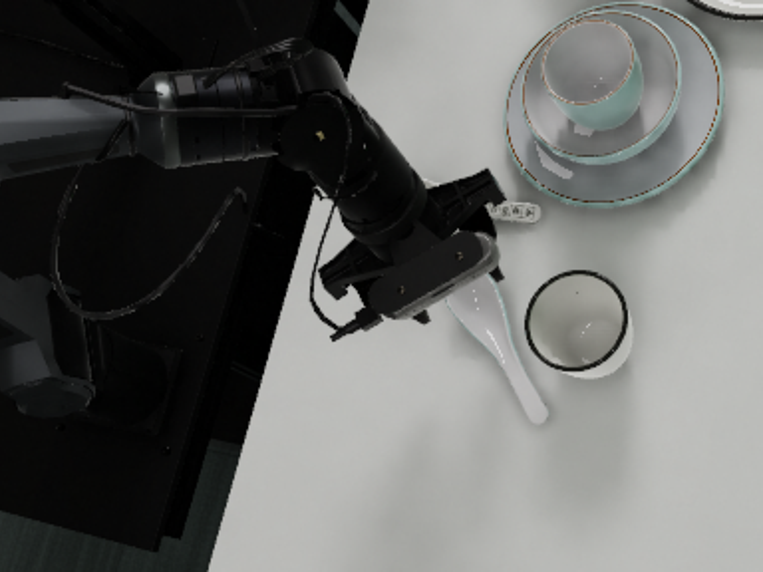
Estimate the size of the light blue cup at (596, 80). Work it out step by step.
True size ≈ 8.5 cm
Opposite edges: (569, 26), (618, 124)
Apparent size = sqrt((618 - 569)^2 + (124 - 26)^2) = 110 px
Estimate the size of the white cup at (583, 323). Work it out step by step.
True size ≈ 7.9 cm
Opposite edges: (524, 323), (631, 323)
Apparent size = 631 - 524 = 107 px
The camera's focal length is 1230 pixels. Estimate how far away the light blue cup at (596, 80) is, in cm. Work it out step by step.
Distance = focal length * true size / apparent size = 1230 * 8.5 / 110 = 95.0 cm
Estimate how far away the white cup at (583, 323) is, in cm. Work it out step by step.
Distance = focal length * true size / apparent size = 1230 * 7.9 / 107 = 90.8 cm
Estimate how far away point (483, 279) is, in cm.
97.9
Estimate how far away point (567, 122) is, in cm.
100.1
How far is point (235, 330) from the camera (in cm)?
112.9
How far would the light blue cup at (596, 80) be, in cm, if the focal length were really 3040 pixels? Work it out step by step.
Distance = focal length * true size / apparent size = 3040 * 8.5 / 110 = 234.9 cm
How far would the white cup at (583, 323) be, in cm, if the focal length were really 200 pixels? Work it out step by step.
Distance = focal length * true size / apparent size = 200 * 7.9 / 107 = 14.8 cm
